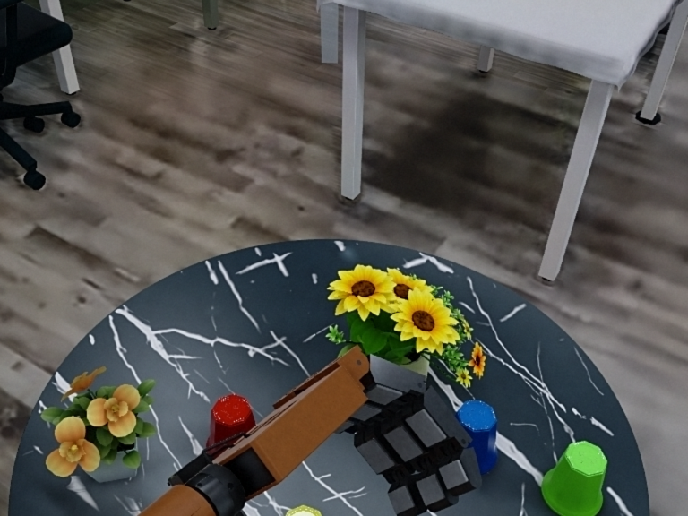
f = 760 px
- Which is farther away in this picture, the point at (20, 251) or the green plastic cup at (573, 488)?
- The point at (20, 251) is the more distant one.
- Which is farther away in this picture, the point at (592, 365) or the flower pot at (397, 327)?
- The point at (592, 365) is the more distant one.
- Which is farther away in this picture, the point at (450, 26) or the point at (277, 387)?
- The point at (450, 26) is the more distant one.
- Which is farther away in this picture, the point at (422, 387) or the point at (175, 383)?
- The point at (175, 383) is the more distant one.
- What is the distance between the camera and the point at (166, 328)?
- It's roughly 113.9 centimetres from the lens.
